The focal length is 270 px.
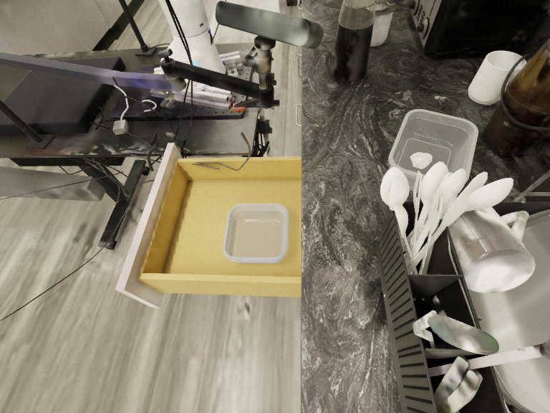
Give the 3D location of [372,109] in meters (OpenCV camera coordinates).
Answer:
(0.245, -0.243, 0.683)

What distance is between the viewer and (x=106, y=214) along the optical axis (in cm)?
166.4

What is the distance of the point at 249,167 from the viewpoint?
29.40 inches

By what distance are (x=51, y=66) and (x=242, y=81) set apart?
389 mm

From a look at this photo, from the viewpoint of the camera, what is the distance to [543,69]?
44.5 centimetres

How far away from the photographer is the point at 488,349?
186 mm

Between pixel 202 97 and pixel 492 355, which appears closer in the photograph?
pixel 492 355

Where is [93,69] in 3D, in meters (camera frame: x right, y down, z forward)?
(-0.336, -0.254, 0.505)

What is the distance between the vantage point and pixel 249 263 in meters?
0.655

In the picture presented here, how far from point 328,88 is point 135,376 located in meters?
1.372

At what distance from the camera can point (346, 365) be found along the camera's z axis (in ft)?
1.303

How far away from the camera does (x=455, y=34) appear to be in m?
0.720

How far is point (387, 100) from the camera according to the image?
2.281 ft

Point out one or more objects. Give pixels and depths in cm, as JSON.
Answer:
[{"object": "mug", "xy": [493, 241], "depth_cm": 28.8}, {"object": "silver utensil", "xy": [488, 343], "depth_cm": 18.8}, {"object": "clear plastic bowl", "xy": [269, 233], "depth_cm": 69.2}, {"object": "white spoon", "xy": [404, 221], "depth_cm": 32.5}]

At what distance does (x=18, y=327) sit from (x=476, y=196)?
1.911m

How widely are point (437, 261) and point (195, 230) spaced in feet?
1.826

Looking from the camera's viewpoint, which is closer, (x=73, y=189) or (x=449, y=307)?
(x=449, y=307)

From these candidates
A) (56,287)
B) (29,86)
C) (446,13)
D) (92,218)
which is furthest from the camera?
(92,218)
